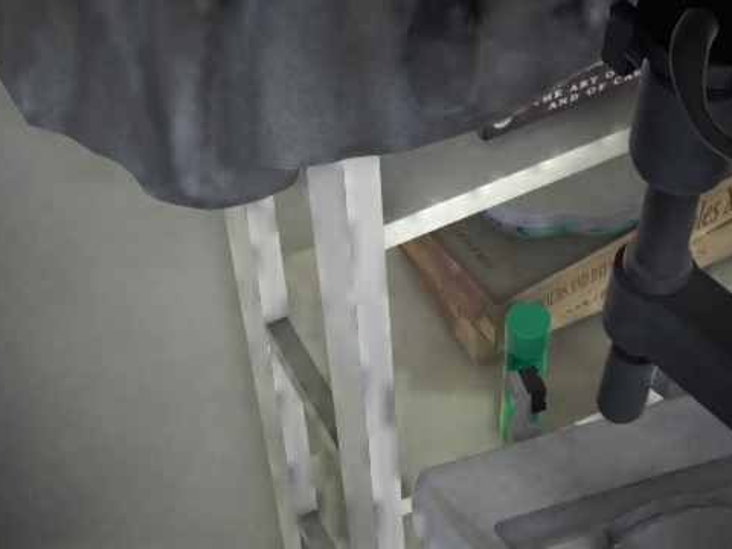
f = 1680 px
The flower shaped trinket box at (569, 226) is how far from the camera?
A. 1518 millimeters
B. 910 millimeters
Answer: B
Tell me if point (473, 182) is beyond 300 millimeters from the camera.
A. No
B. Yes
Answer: B
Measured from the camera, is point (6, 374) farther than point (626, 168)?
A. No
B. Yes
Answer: B
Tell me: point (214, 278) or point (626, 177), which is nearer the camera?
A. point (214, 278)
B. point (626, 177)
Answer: B
